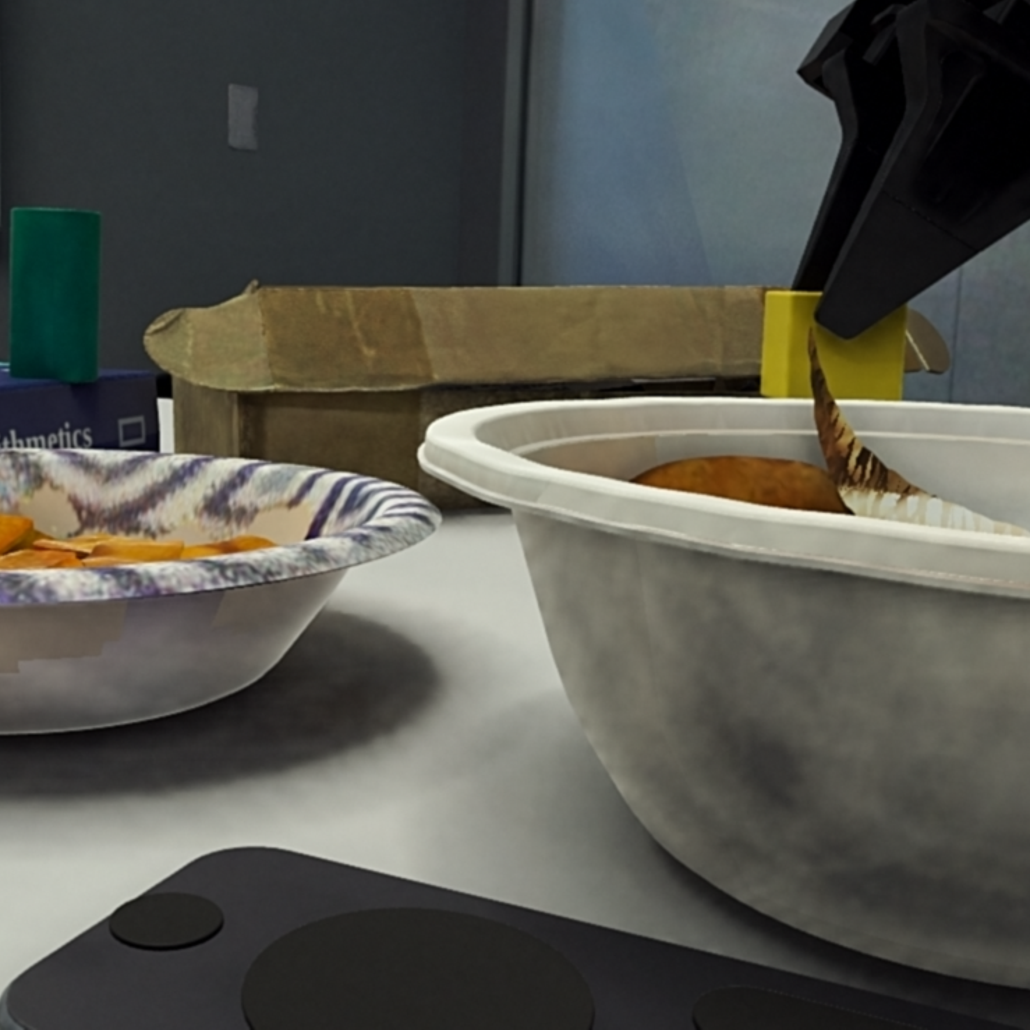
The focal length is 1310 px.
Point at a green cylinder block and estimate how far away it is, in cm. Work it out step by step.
Pixel: (46, 276)
Endpoints: (52, 378), (56, 209)
Apparent size = √((56 - 52)² + (378 - 209)²) = 169 px
Actual size ≈ 5.7 cm
Distance from the camera = focal length × actual size / apparent size = 1310 × 5.7 / 169 = 44.2 cm
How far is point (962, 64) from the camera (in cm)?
29.6
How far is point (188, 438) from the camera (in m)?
0.503
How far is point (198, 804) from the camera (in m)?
0.194
